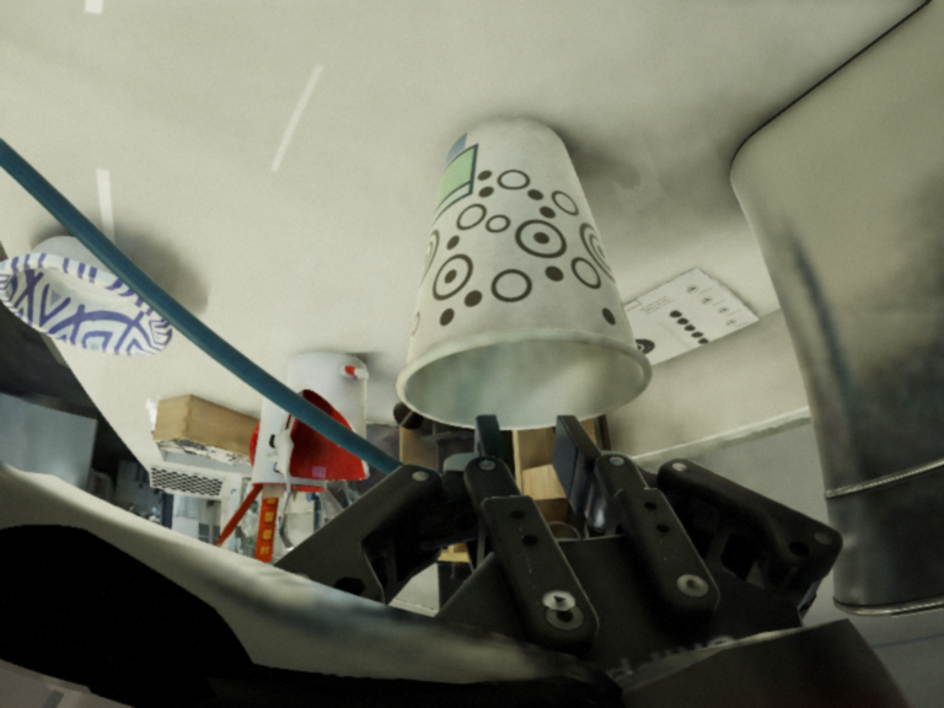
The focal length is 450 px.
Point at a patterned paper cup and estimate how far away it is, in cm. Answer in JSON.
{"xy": [491, 247], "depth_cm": 13.5}
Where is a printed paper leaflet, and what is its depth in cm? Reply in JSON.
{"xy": [652, 318], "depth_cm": 34.8}
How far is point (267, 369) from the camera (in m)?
0.44
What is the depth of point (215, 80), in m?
0.14
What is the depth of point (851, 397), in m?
0.12
